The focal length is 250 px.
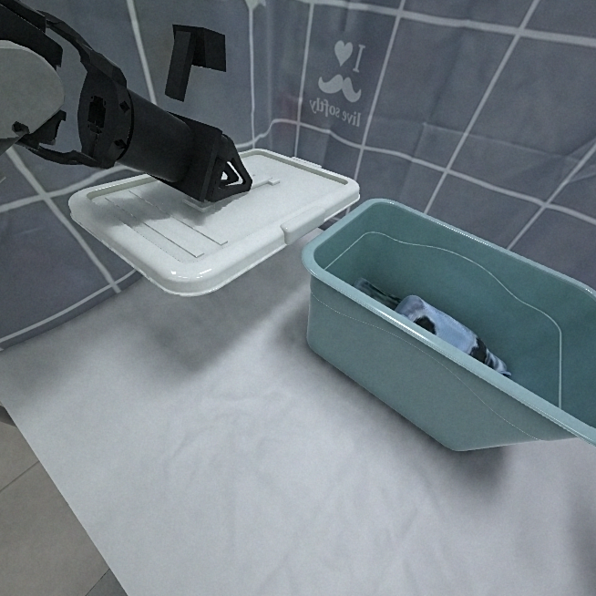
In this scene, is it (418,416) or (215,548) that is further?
(418,416)

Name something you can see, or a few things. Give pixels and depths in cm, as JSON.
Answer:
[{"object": "white plastic box lid", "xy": [191, 255], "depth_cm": 23.4}, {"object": "teal plastic box", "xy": [525, 301], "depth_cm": 33.1}]

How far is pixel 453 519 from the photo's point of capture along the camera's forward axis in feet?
0.890

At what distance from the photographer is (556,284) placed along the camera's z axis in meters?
0.302

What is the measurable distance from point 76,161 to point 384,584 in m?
0.467

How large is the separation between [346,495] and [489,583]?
0.512 ft

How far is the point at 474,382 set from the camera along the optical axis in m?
0.219

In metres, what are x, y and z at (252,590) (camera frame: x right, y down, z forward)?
(-0.041, 0.269, 0.224)

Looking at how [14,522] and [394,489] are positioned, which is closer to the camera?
[394,489]

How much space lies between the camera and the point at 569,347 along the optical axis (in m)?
0.276

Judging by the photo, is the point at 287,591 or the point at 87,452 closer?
the point at 287,591

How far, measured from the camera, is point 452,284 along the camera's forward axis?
1.241ft

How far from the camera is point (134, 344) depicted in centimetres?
37.2

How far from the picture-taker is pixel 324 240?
29.2 centimetres

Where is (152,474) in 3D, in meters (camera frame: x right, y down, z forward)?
(-0.159, 0.194, 0.273)

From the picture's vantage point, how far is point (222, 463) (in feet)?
0.938

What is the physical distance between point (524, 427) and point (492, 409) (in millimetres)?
26

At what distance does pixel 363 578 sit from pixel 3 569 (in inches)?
42.96
